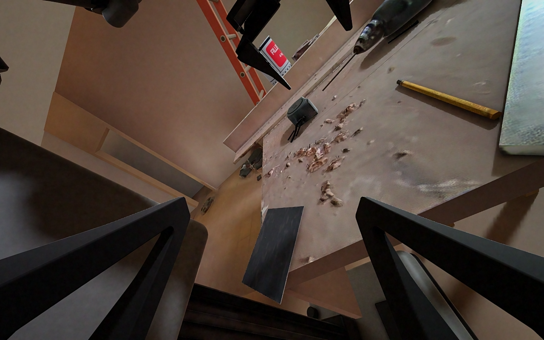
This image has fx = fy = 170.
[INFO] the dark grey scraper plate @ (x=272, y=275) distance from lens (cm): 23.1
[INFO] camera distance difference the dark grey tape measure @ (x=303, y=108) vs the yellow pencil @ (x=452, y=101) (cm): 22.8
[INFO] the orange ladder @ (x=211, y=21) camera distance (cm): 108.5
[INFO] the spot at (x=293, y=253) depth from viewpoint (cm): 22.9
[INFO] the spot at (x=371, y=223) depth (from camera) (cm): 7.7
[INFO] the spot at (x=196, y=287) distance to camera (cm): 30.0
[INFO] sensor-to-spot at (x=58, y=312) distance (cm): 12.4
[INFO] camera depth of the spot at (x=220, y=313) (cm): 31.6
